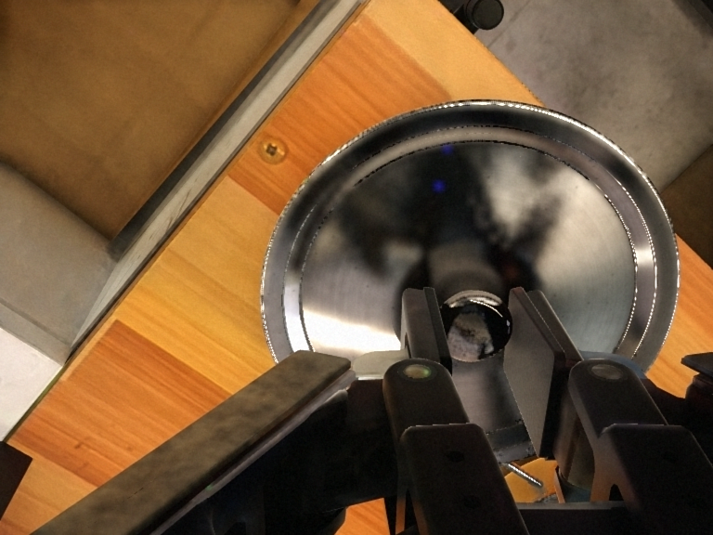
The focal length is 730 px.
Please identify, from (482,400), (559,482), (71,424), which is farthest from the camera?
(71,424)

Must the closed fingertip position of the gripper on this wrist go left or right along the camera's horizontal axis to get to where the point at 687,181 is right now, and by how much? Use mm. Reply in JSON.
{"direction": "right", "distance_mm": 344}

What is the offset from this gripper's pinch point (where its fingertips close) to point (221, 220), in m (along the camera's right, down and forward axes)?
(-0.067, -0.027, 0.049)

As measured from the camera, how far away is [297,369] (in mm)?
119

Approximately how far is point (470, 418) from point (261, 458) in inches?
3.89

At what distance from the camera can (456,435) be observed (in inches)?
3.98

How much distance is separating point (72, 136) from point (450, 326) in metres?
0.207

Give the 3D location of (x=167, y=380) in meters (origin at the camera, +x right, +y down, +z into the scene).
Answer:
(-0.063, 0.037, 0.242)

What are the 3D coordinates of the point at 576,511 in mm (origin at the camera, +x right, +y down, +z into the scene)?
(30, 33, 98)

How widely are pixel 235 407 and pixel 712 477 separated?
0.065 m

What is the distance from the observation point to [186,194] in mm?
260

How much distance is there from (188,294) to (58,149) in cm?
12.0

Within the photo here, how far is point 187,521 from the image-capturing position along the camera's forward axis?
0.090 m

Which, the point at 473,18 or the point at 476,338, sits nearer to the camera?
the point at 476,338

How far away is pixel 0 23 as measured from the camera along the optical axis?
0.278 metres

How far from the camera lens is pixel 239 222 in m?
0.222

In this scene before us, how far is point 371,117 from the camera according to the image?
0.212m

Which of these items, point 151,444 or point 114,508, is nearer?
point 114,508

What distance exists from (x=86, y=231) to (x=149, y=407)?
0.107 metres

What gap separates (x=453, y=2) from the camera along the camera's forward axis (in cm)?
38.5

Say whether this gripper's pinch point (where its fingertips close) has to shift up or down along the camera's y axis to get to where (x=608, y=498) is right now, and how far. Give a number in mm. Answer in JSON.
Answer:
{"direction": "down", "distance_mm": 20}

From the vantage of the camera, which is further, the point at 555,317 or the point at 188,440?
the point at 555,317

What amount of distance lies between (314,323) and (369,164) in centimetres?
4.3

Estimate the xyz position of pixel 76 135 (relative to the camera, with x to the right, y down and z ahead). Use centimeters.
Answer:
(-11.6, -5.5, 30.2)

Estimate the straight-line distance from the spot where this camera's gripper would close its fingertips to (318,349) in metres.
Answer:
0.038

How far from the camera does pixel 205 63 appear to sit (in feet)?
0.931

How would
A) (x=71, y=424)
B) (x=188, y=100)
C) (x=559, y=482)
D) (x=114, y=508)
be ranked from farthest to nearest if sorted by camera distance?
(x=188, y=100)
(x=71, y=424)
(x=559, y=482)
(x=114, y=508)
